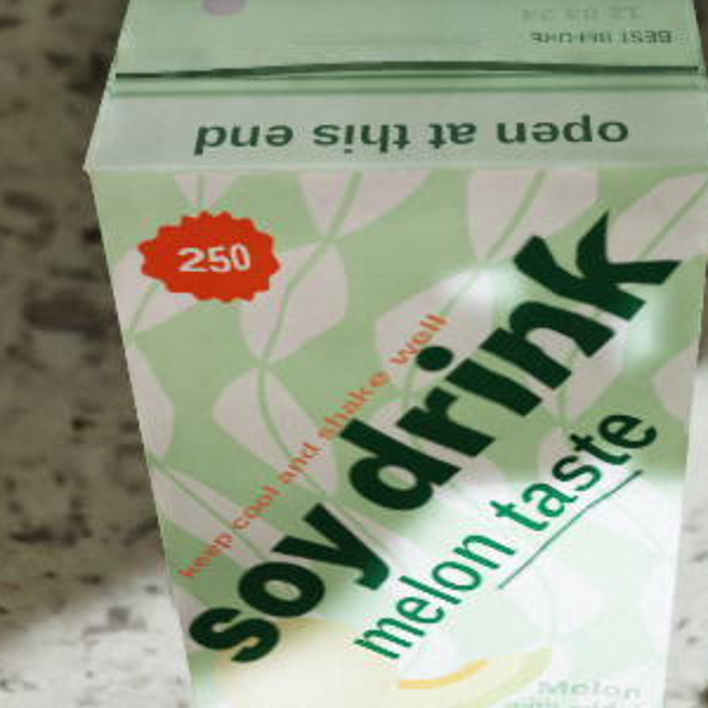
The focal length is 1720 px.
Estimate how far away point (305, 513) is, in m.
0.213
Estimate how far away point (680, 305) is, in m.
0.191
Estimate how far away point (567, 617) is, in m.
0.227
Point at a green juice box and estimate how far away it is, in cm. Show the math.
Position in the image: (333, 343)
Edges: (120, 330), (700, 330)
Span in the image = 700 - 120 = 580 px
Physical span: about 6.5 cm
Distance = focal length * physical span / span in the image = 1720 * 6.5 / 580 = 19.3 cm
